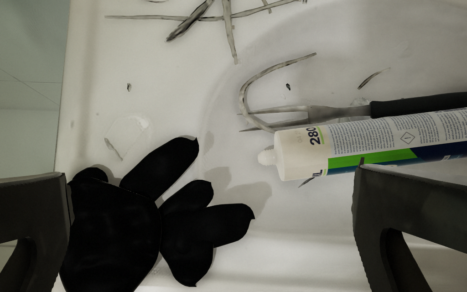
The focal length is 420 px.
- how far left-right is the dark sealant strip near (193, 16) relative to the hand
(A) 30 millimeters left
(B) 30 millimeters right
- (A)
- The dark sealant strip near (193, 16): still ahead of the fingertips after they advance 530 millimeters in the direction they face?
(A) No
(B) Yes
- (A)
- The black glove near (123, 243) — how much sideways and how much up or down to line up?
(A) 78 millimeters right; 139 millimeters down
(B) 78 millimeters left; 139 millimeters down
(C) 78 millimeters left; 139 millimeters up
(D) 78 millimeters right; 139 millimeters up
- (B)
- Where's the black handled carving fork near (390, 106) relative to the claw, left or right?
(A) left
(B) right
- (B)
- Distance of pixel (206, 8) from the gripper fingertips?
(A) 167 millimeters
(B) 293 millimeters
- (B)
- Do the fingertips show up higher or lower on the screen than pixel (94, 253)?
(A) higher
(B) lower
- (A)
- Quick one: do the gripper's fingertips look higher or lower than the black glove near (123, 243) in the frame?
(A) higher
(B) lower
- (A)
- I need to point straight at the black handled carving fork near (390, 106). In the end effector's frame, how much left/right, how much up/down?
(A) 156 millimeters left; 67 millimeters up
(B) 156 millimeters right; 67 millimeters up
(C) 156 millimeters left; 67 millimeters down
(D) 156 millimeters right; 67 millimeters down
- (D)
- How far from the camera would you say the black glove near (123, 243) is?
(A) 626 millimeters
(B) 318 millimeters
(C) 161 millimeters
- (B)
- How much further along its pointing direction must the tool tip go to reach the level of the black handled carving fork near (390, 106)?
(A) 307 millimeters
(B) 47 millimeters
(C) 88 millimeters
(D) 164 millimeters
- (A)
